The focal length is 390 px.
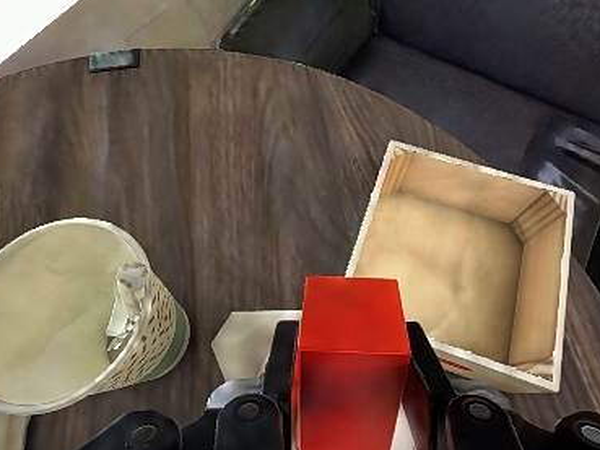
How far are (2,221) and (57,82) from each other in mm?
151

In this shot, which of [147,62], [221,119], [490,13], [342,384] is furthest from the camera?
[490,13]

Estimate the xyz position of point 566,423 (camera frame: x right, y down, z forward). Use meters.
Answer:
(0.050, 0.037, 0.072)

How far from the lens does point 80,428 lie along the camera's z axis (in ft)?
0.897

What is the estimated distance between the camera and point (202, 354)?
287 millimetres

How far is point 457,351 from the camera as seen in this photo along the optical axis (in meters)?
0.221

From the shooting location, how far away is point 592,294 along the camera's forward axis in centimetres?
29.0

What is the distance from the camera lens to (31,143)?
366 mm

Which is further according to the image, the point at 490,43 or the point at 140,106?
the point at 490,43

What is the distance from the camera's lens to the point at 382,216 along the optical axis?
31.9 cm

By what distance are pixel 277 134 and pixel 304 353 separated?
0.286 metres

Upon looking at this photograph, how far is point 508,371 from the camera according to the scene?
0.708 feet

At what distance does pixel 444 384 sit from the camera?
0.088 metres

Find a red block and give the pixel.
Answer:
(352, 413)

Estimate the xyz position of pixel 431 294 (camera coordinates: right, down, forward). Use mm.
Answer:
(101, 53, 293)

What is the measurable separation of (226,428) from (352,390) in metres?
0.044

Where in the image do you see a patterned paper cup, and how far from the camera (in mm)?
(34,296), 226 mm

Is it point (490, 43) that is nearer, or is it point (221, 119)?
point (221, 119)

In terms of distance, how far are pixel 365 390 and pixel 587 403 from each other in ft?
0.822
